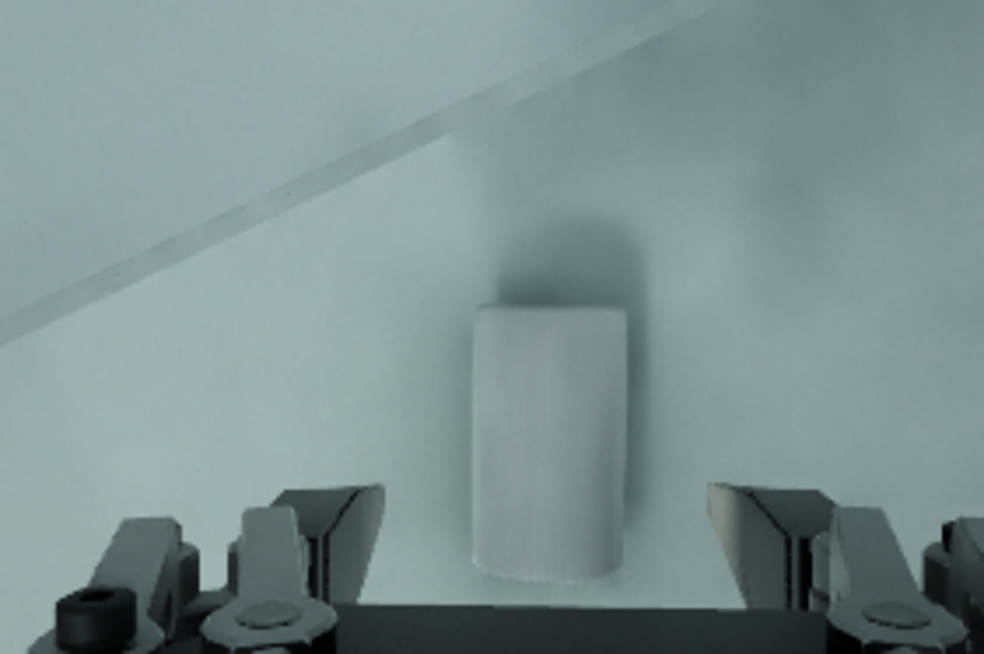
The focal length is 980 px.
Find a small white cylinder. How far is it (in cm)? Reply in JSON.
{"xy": [544, 480], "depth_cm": 22.0}
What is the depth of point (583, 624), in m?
0.10
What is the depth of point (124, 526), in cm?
10.8
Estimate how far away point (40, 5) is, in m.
0.14
